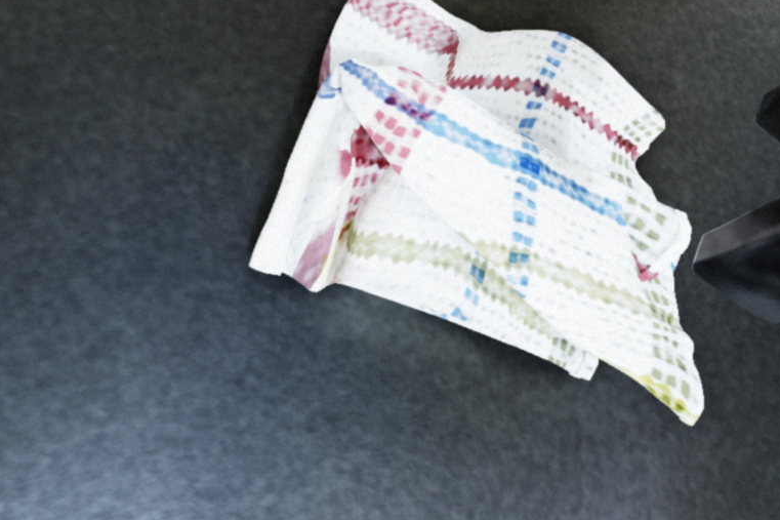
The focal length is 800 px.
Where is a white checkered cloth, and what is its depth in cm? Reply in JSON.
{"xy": [412, 91], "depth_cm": 21.1}
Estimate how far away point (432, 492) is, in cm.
23.9
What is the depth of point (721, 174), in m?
0.318
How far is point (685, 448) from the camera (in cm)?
27.6
